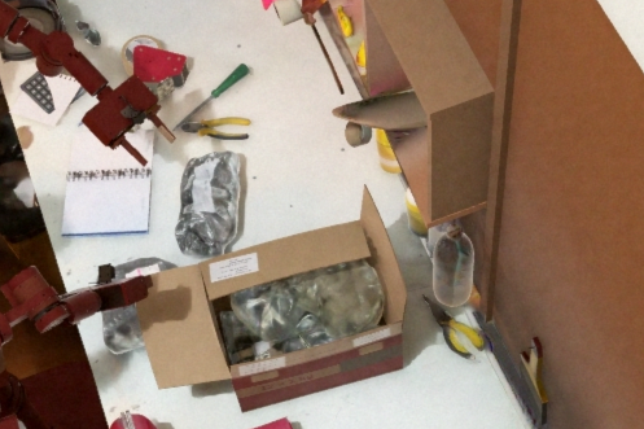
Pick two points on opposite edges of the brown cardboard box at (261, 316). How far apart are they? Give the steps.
True size ≈ 52.1 cm
Edges: (147, 355), (401, 270)
Size in pixels = √((401 − 147)² + (355 − 270)²) = 268 px
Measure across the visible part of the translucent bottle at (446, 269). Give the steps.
True size ≈ 7.9 cm
Edges: (433, 269), (472, 269)
Size in pixels = 472 − 433 = 39 px
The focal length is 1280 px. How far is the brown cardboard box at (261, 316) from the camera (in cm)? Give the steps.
Depth = focal length × true size ÷ size in pixels = 1280 × 52.1 ÷ 268 = 248.8 cm
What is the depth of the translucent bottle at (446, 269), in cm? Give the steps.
Depth = focal length × true size ÷ size in pixels = 1280 × 7.9 ÷ 39 = 259.3 cm
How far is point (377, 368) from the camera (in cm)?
260.7
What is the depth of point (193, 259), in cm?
281.6
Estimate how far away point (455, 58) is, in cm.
211.9
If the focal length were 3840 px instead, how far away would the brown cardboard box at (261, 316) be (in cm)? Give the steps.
Depth = focal length × true size ÷ size in pixels = 3840 × 52.1 ÷ 268 = 746.5 cm
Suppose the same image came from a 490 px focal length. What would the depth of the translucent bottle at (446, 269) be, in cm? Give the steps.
Depth = focal length × true size ÷ size in pixels = 490 × 7.9 ÷ 39 = 99.3 cm
